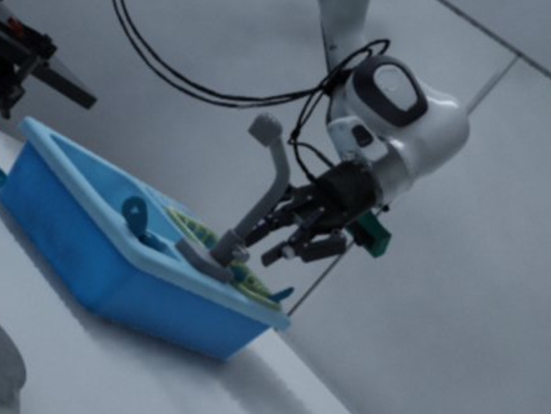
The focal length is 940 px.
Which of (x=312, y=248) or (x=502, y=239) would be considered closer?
(x=312, y=248)

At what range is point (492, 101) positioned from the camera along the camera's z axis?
5.604 ft

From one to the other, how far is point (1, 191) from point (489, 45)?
0.99 metres

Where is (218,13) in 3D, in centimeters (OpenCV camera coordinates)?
(-12.4, -41.9, 202.9)

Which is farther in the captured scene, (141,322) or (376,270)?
(376,270)

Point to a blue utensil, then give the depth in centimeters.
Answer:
(139,225), 101.2 centimeters

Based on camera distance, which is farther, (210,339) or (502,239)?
(502,239)

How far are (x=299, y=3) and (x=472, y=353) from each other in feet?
2.65

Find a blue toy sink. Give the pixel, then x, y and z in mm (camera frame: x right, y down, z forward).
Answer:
(86,175), at (-247, -41, 1226)

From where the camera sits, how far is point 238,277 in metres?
1.19

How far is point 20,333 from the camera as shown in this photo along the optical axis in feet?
2.74

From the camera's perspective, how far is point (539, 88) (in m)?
1.68

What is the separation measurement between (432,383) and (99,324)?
76.8cm

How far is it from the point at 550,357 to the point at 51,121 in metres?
1.21

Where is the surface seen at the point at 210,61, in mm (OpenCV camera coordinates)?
(-139, -309, 2001)

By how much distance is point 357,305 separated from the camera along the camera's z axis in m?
1.71

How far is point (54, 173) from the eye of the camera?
1.07m

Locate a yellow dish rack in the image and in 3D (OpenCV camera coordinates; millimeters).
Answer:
(261, 290), at (-19, 114, 1278)

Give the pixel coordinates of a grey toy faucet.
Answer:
[263, 133]

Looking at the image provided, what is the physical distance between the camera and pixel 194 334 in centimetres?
118.8

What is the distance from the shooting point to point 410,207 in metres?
1.72
